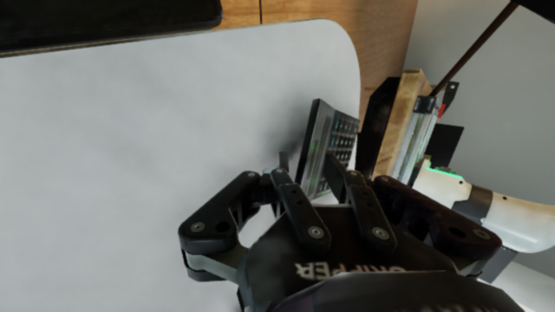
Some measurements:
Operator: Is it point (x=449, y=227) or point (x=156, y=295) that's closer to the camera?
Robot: point (x=449, y=227)
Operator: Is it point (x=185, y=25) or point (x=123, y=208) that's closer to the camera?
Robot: point (x=123, y=208)
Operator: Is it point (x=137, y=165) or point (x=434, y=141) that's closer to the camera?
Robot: point (x=137, y=165)
